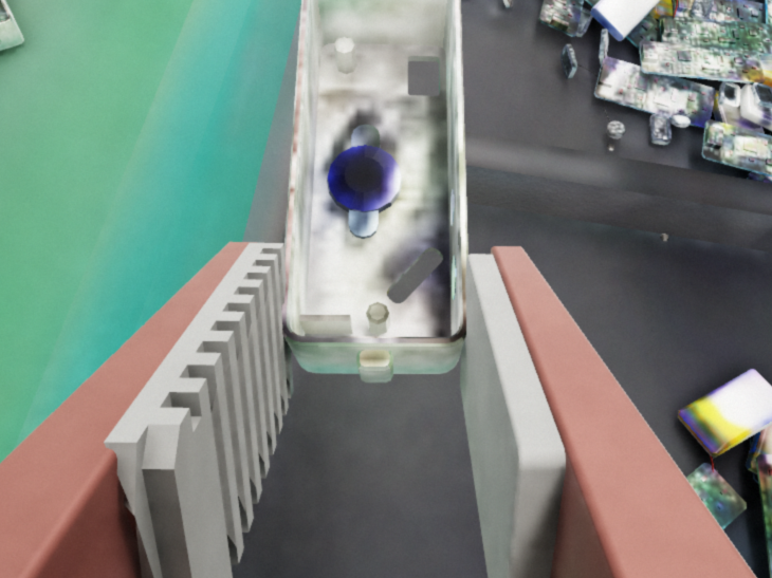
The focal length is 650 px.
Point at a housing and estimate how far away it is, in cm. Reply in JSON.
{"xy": [377, 198], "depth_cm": 9.5}
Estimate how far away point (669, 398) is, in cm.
22.6
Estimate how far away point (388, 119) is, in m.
0.101
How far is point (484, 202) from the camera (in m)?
0.246
